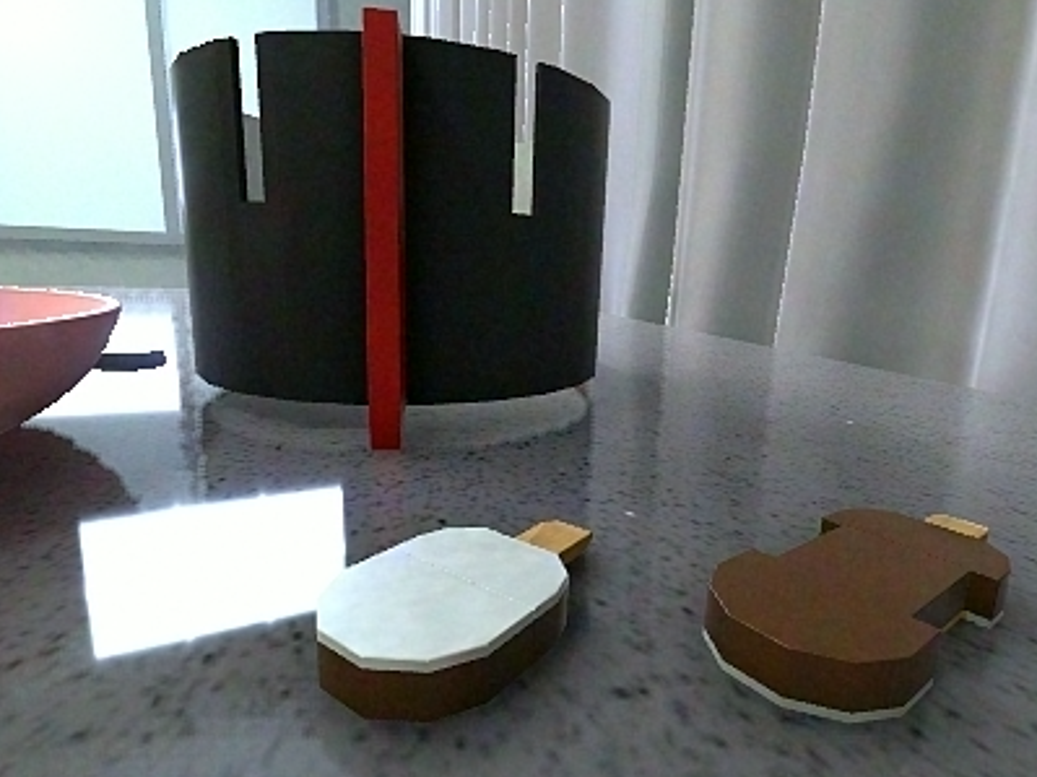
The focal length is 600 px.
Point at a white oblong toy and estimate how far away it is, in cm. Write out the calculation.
Location: (484, 619)
Opposite edges: (317, 633), (566, 615)
Apparent span = √((566 - 317)² + (633 - 615)²) = 250 px
Physical span ≈ 3.1 cm
Distance from the camera = focal length × physical span / apparent span = 600 × 3.1 / 250 = 7.4 cm
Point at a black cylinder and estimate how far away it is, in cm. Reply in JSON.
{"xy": [440, 276], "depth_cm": 17.3}
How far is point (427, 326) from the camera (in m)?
0.17
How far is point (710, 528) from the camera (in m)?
0.12
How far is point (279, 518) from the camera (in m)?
0.12
